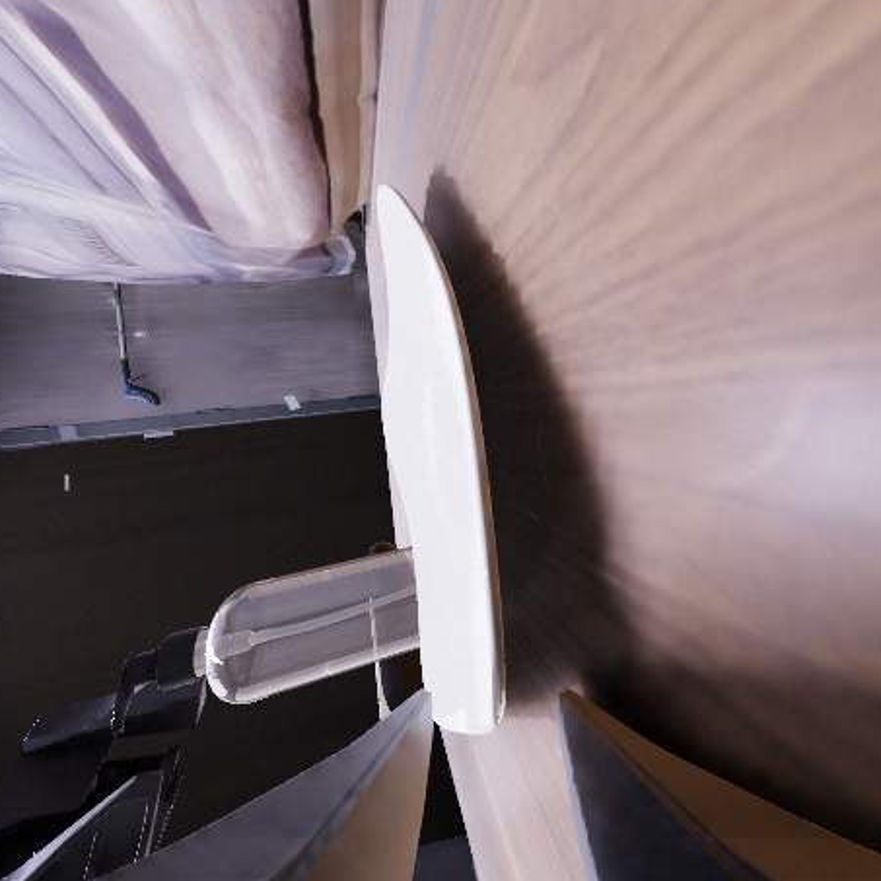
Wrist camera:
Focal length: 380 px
Along the gripper's own axes, point (296, 125) is offset from the fingertips by 16 cm to the left, 23 cm up and 29 cm forward.
To be level with the clear dispenser bottle located at (263, 644), the gripper must still advance 12 cm.
The vertical component of point (584, 279)'s offset from the gripper axis, in the wrist image, is 9 cm up.
The side-to-side move that centers the gripper on the clear dispenser bottle located at (263, 644) is 14 cm to the left.
Straight-line range from the fingertips to the white plate located at (428, 500): 16 cm.
Relative to the end effector, point (584, 279) falls on the right.
